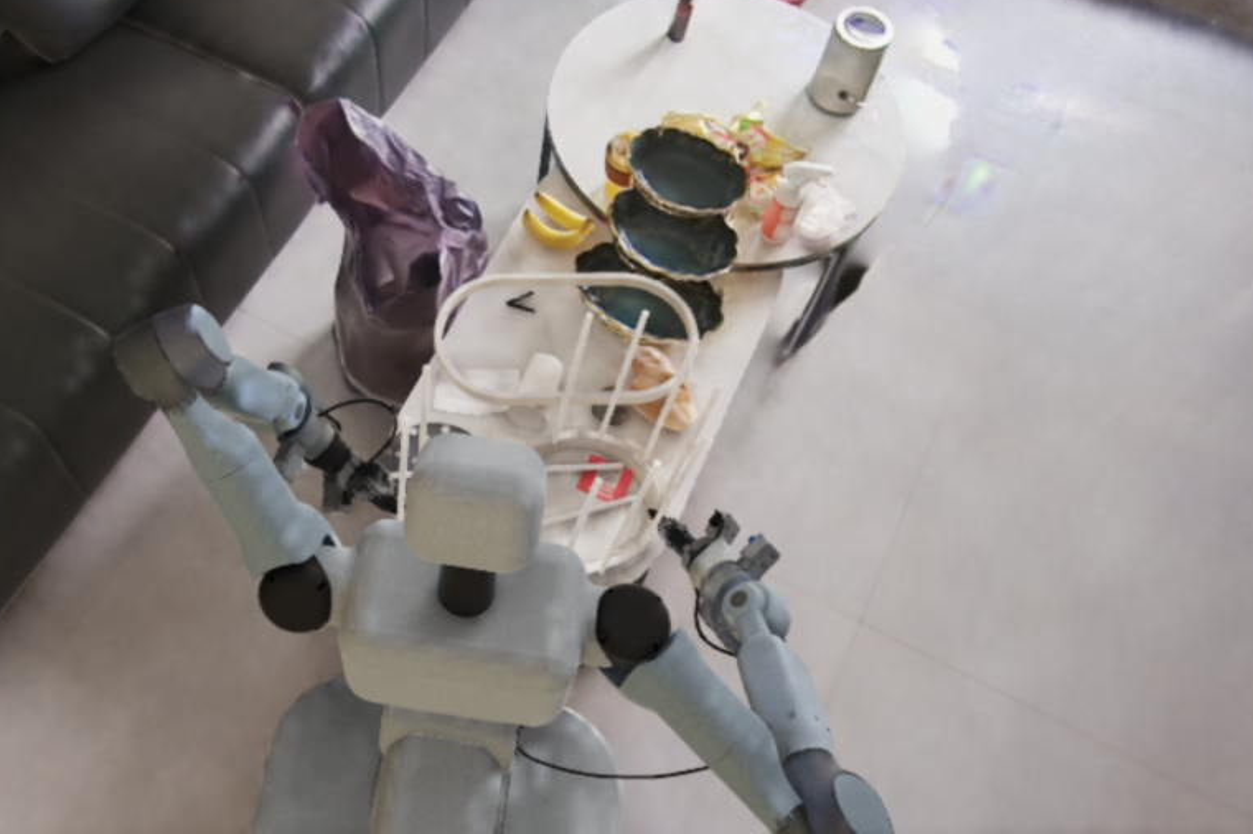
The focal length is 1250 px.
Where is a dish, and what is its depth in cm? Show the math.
Position in the image: (670, 163)
Edges: (626, 147), (746, 195)
Apparent size = √((746 − 626)² + (195 − 147)²) = 129 px
Real size ≈ 20.3 cm
Distance = focal length × real size / apparent size = 1250 × 20.3 / 129 = 196.7 cm
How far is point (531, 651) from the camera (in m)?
1.517
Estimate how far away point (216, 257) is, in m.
2.419
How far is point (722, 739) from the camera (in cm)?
150.5
